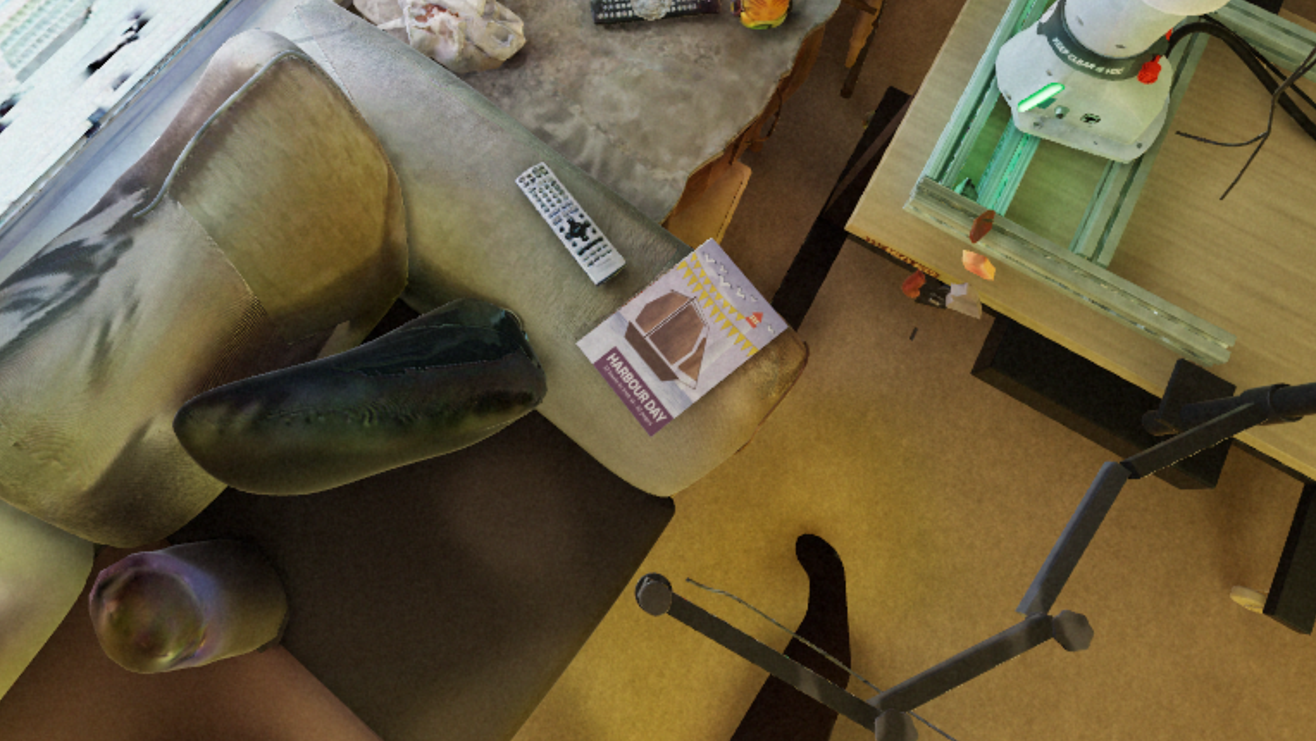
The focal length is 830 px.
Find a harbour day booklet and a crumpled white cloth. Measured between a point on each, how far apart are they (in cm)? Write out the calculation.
Harbour day booklet: pixel (701, 321), depth ≈ 107.9 cm
Crumpled white cloth: pixel (431, 2), depth ≈ 129.7 cm
Offset in the image plane ≈ 62.3 cm
Depth offset = 129.7 - 107.9 = 21.8 cm
Total distance = sqrt(offset in the image plane^2 + depth offset^2) = sqrt(62.3^2 + 21.8^2) = 66.0 cm
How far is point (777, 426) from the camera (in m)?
1.748
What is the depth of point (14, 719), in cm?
119.3
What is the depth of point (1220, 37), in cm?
110.2
